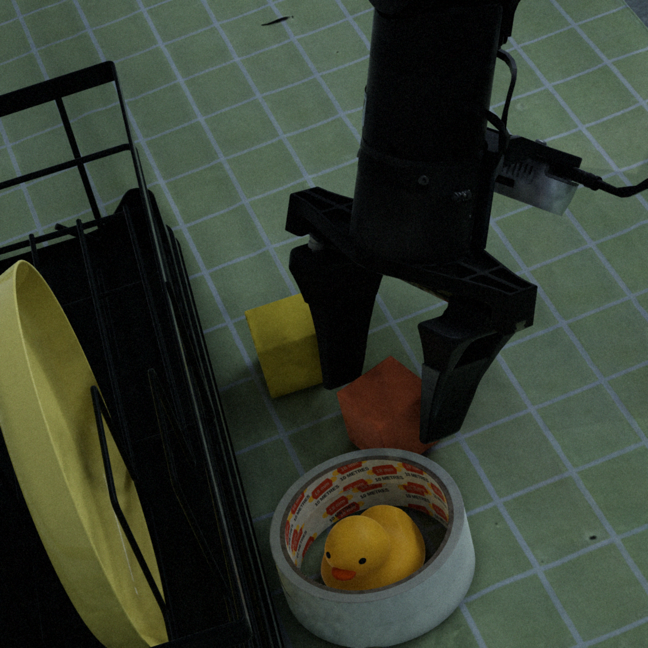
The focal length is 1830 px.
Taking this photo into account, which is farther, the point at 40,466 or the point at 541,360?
the point at 541,360

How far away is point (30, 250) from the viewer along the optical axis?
1.087 metres

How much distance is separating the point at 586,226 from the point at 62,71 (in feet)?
1.314

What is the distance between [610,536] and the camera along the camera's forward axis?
84.6cm

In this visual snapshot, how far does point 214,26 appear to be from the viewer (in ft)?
4.007

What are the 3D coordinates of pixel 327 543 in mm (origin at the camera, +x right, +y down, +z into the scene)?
(2, 100, 830)

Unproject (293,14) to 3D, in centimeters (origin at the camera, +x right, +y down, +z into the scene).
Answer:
(-2.0, -20.5, 121.2)

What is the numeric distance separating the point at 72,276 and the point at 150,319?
67mm

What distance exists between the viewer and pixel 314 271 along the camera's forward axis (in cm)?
88.0

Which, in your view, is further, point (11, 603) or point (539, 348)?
point (539, 348)

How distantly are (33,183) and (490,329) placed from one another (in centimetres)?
40.2

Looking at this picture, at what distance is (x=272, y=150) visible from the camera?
111.0 cm

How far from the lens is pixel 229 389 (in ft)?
3.173

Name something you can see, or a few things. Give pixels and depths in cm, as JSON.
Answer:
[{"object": "white tape roll", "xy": [292, 515], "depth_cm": 85.4}, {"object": "black dish rack", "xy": [223, 636], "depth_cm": 69.1}]

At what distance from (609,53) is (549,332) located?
238 millimetres

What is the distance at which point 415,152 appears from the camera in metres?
0.818

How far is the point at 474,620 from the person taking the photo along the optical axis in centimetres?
82.5

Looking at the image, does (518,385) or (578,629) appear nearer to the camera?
(578,629)
